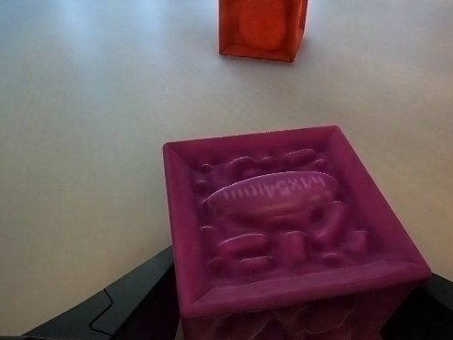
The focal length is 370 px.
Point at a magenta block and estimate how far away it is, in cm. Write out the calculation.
Location: (252, 232)
Edges: (174, 264), (411, 240)
Size in pixels = sqrt((411 - 174)^2 + (264 - 240)^2) = 238 px
Real size ≈ 5.3 cm
Depth = focal length * real size / size in pixels = 370 * 5.3 / 238 = 8.2 cm
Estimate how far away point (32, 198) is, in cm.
17.3
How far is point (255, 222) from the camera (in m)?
0.092
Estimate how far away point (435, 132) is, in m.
0.209
